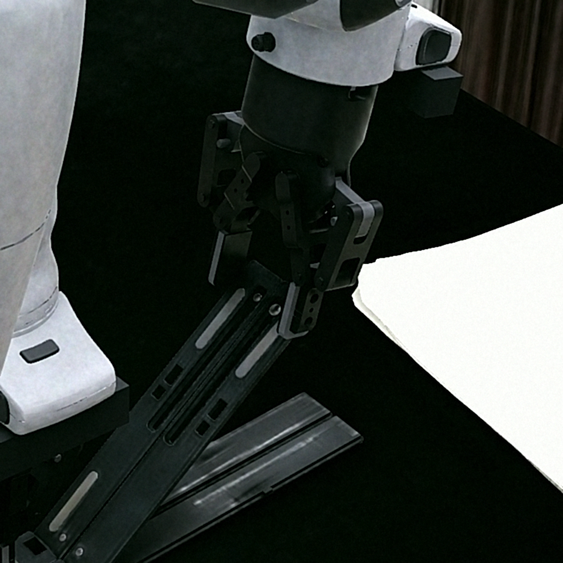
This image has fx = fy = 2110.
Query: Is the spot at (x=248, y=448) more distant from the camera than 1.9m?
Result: no
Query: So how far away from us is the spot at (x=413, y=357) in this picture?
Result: around 1.47m
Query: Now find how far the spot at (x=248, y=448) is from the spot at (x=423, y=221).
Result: around 0.31m
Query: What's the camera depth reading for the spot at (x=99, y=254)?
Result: around 1.57m
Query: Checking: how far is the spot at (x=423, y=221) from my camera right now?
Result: around 1.61m
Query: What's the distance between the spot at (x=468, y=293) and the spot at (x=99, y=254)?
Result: around 0.28m
